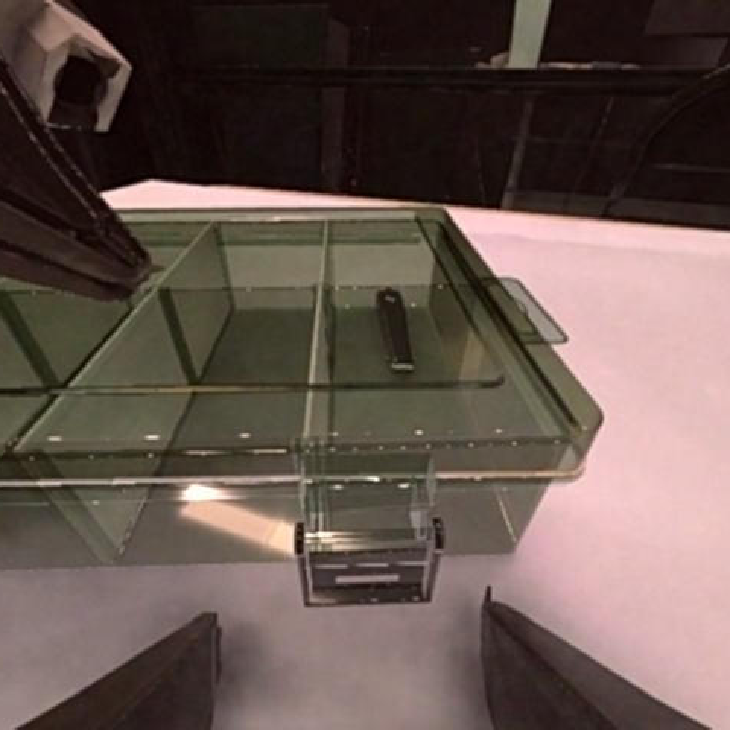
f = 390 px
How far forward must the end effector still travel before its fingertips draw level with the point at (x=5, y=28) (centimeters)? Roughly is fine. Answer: 7 centimeters
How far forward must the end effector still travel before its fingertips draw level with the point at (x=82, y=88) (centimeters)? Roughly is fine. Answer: 10 centimeters
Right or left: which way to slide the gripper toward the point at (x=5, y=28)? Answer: Left
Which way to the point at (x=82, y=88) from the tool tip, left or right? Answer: Left
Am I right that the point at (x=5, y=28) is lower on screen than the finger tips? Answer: No
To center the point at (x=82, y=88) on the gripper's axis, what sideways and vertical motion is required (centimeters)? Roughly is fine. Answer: Left 11 centimeters, then up 15 centimeters
